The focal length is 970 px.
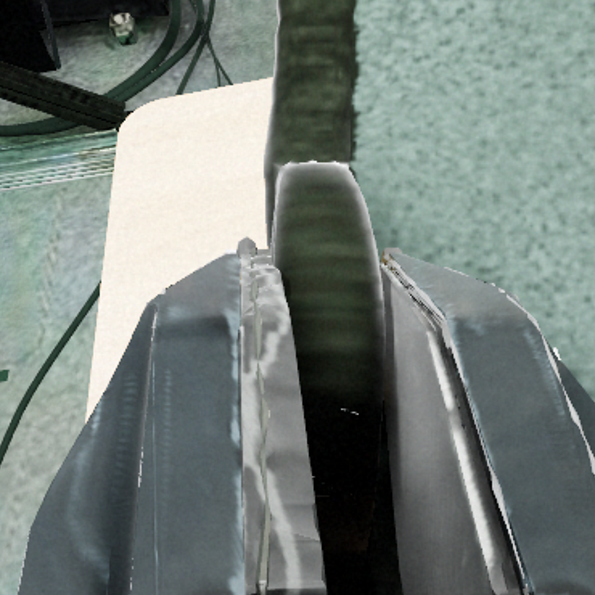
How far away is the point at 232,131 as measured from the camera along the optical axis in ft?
1.68

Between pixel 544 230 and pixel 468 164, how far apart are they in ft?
0.04

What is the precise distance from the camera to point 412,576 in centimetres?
8.0

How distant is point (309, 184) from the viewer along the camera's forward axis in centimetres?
9.3

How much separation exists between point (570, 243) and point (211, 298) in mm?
49

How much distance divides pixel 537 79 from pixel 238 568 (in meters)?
0.08

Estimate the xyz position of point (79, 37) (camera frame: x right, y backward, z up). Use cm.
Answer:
(-38.7, -170.7, 46.2)

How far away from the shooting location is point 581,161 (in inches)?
4.41

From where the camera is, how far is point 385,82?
11.4cm

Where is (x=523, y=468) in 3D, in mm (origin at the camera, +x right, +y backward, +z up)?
(13, -60, -10)

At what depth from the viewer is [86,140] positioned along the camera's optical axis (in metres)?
1.45

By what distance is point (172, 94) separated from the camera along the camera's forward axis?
156.0cm

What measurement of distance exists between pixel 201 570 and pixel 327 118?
67mm

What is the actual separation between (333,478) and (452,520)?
2.4 cm

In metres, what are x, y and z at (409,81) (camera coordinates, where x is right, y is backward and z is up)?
(0.013, -0.114, 0.025)

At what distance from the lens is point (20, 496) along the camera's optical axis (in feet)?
3.75

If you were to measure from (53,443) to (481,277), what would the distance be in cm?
113.6

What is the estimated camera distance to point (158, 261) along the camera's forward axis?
46.5 cm
